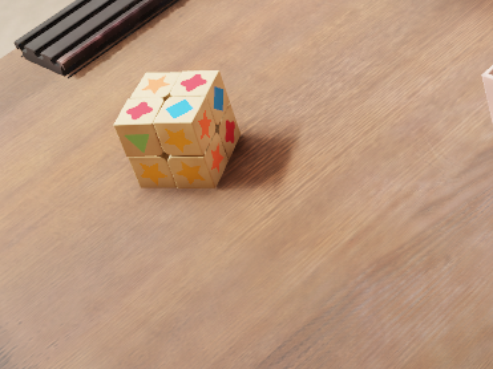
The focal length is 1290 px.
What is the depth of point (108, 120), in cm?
83.4
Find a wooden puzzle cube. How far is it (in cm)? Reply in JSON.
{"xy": [176, 121], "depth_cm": 72.6}
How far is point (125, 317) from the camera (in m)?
0.68
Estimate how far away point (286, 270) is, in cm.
68.1
